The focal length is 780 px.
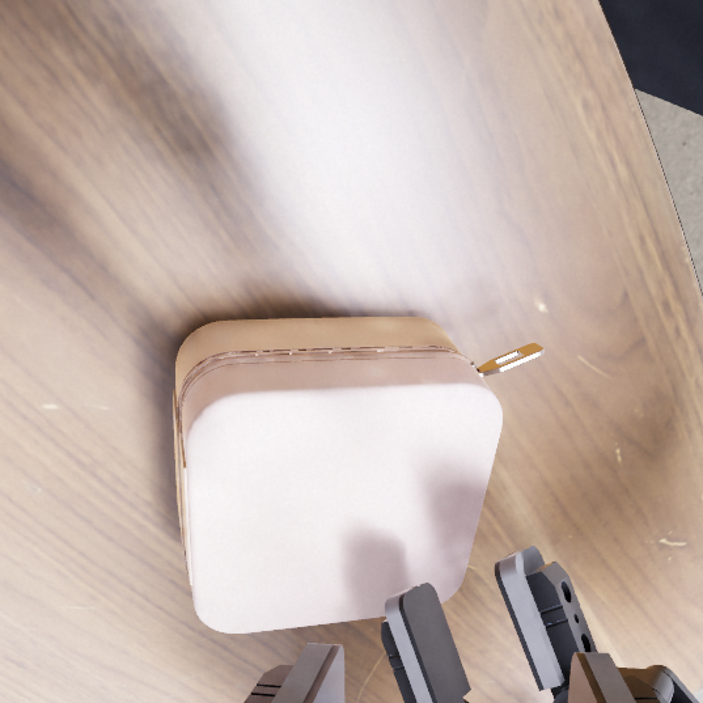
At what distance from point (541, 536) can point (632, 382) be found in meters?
0.085

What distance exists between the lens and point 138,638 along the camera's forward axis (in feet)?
1.027

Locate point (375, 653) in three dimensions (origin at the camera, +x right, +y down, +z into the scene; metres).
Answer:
(0.010, 0.146, 0.356)

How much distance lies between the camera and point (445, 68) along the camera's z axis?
231 mm

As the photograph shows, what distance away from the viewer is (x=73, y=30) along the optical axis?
0.655 feet

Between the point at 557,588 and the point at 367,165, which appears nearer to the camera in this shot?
the point at 557,588

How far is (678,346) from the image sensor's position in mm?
308

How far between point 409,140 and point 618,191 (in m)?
0.081

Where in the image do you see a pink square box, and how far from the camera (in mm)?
(361, 409), 222 mm

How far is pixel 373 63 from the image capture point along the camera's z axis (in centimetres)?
22.6

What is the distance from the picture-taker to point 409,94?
0.233 meters

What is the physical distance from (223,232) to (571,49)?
126mm

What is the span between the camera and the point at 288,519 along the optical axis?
234 mm

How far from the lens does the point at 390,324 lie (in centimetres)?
26.0

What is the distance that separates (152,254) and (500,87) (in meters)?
0.121

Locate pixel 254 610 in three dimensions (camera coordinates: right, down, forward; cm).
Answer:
(-3.4, 8.6, 25.0)
